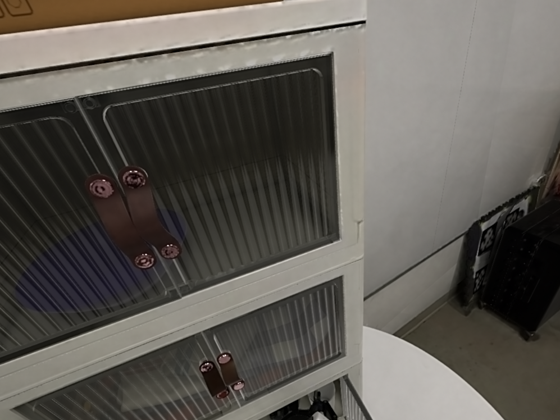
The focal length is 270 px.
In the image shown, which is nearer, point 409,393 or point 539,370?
point 409,393

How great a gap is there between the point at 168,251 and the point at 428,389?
762 millimetres

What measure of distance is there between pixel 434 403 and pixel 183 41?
34.17 inches

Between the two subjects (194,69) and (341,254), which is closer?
(194,69)

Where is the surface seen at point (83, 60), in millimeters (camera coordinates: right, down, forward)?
(-125, -95, 187)

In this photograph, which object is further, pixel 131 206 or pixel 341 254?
pixel 341 254

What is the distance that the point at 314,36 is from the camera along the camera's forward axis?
0.223m

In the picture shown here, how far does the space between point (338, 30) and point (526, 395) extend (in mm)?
1801

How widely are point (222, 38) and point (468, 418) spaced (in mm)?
878

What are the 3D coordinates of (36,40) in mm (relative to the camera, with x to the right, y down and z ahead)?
(-145, -101, 177)

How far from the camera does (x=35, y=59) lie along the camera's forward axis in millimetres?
180

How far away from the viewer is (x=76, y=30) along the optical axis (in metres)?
0.180

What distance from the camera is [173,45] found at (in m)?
0.198

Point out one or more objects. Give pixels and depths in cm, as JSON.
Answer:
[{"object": "white cabinet", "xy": [118, 409], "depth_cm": 35.2}]

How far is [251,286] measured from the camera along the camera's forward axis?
1.061 ft

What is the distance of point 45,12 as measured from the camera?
0.183m

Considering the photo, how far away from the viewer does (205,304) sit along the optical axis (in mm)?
313

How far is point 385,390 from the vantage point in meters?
0.685
